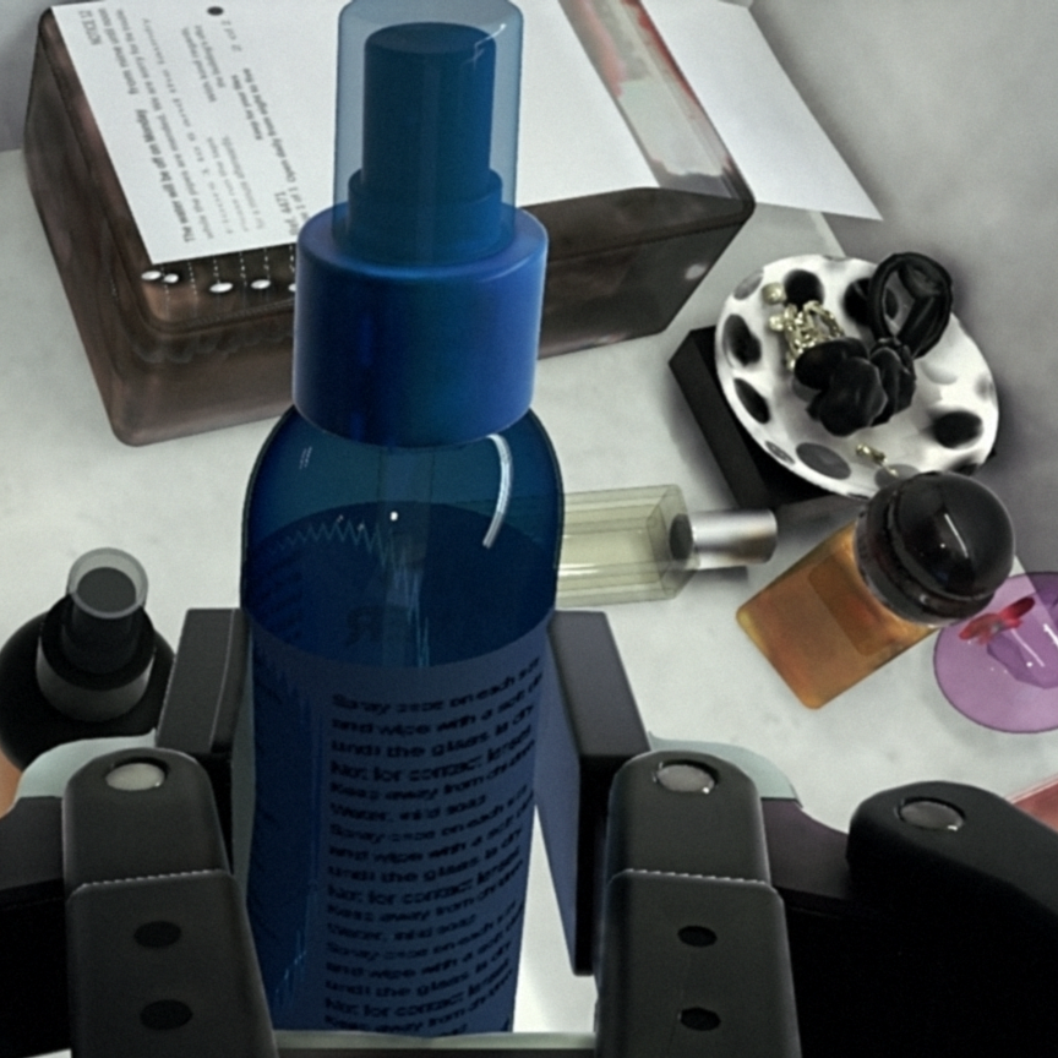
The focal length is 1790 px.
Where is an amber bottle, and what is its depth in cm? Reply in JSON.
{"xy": [828, 625], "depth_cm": 54.1}
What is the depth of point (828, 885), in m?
0.14
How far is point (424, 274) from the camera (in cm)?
15.7
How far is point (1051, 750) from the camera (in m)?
0.57
